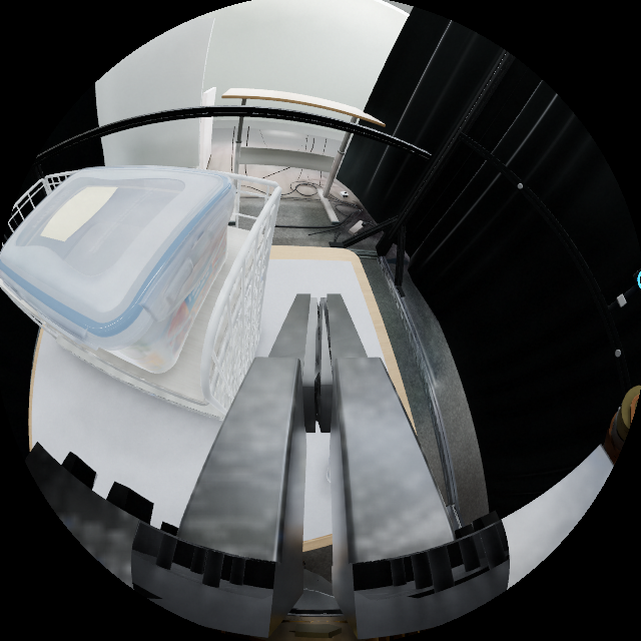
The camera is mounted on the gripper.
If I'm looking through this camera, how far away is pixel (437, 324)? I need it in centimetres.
134.2 cm
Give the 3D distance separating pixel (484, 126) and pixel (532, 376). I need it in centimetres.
131.7 cm
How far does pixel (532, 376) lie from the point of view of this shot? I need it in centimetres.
71.5 cm
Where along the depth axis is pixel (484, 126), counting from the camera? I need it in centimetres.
65.6 cm
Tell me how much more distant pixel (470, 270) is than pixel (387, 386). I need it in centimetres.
102.0 cm
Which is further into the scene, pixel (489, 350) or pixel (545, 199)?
Pixel (489, 350)
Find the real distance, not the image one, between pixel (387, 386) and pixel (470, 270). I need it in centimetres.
134.3 cm
